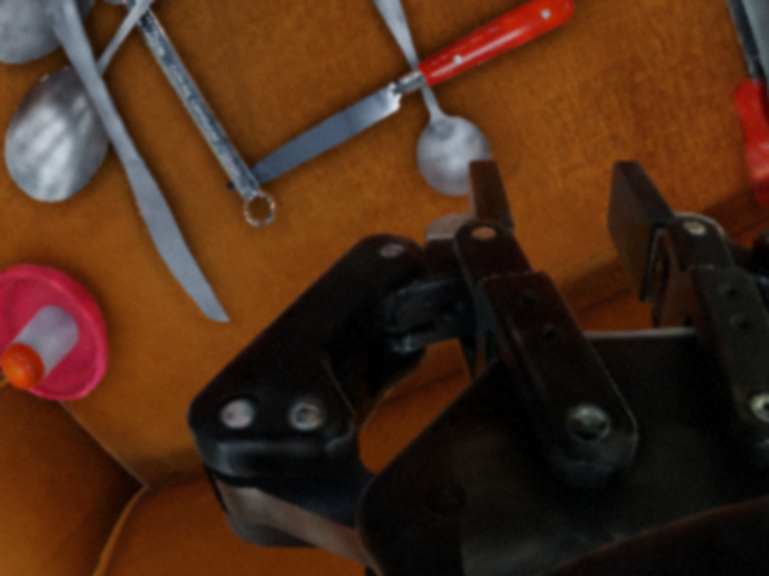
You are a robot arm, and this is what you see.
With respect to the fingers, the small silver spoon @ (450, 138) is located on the left.
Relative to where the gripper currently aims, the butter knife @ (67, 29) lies 22.4 cm to the left and 2.9 cm up.
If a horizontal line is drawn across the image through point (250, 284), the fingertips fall above it.
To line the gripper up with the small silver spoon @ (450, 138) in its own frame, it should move 2.2 cm to the left and 4.4 cm down.
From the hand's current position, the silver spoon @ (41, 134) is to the left.
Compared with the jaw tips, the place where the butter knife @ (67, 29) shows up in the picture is higher.
